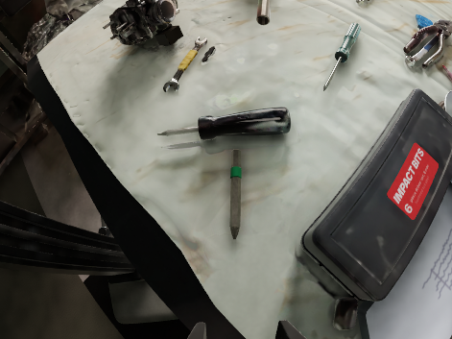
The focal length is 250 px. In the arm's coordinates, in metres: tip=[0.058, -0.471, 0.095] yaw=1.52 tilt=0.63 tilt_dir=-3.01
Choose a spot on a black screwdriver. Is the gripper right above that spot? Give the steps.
Black screwdriver: at (258, 119)
Going straight down, the gripper lands at: (248, 296)
Gap right in the picture ≈ 0.015 m
Gap up in the picture ≈ 0.156 m
Picture right, in the arm's axes = (cos(yaw), sin(yaw)) = (cos(1.52), sin(1.52)) = (0.051, 0.999)
Picture up, in the arm's axes = (-sin(yaw), cos(yaw)) = (-0.999, 0.051)
Move = gap right × picture right + gap up × picture up = 0.015 × (0.051, 0.999) + 0.156 × (-0.999, 0.051) = (-0.155, 0.023) m
Goal = tip + move = (0.058, -0.471) + (-0.155, 0.023) = (-0.097, -0.448) m
Distance to move = √((-0.155)² + 0.023²) = 0.157 m
Lined up (within 0.02 m)? 0.157 ≥ 0.02, so no
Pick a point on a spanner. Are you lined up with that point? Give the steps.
Spanner: at (175, 81)
Going straight down, the gripper lands at: (248, 296)
Gap right in the picture ≈ -0.079 m
Gap up in the picture ≈ 0.232 m
Picture right, in the arm's axes = (cos(yaw), sin(yaw)) = (cos(1.52), sin(1.52)) = (0.051, 0.999)
Picture up, in the arm's axes = (-sin(yaw), cos(yaw)) = (-0.999, 0.051)
Move = gap right × picture right + gap up × picture up = -0.079 × (0.051, 0.999) + 0.232 × (-0.999, 0.051) = (-0.236, -0.067) m
Goal = tip + move = (0.058, -0.471) + (-0.236, -0.067) = (-0.178, -0.538) m
Distance to move = √((-0.236)² + (-0.067)²) = 0.245 m
Lined up (within 0.02 m)? 0.245 ≥ 0.02, so no
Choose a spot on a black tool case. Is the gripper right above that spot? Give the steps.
Black tool case: at (391, 233)
Going straight down, the gripper lands at: (248, 296)
Gap right in the picture ≈ 0.109 m
Gap up in the picture ≈ 0.041 m
Picture right, in the arm's axes = (cos(yaw), sin(yaw)) = (cos(1.52), sin(1.52)) = (0.051, 0.999)
Picture up, in the arm's axes = (-sin(yaw), cos(yaw)) = (-0.999, 0.051)
Move = gap right × picture right + gap up × picture up = 0.109 × (0.051, 0.999) + 0.041 × (-0.999, 0.051) = (-0.035, 0.111) m
Goal = tip + move = (0.058, -0.471) + (-0.035, 0.111) = (0.023, -0.360) m
Distance to move = √((-0.035)² + 0.111²) = 0.116 m
Lined up (within 0.02 m)? 0.116 ≥ 0.02, so no
